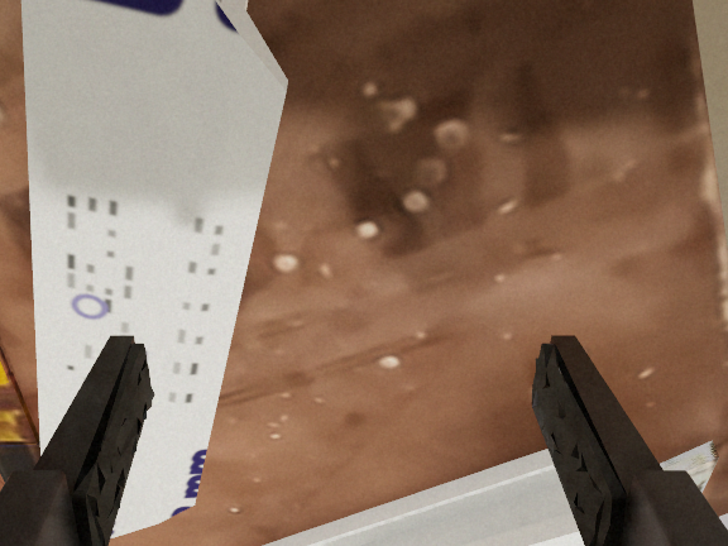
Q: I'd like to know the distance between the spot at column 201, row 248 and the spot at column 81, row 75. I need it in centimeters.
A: 5.1
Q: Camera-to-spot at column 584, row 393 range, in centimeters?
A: 12.5
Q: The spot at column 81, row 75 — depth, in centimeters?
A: 15.4
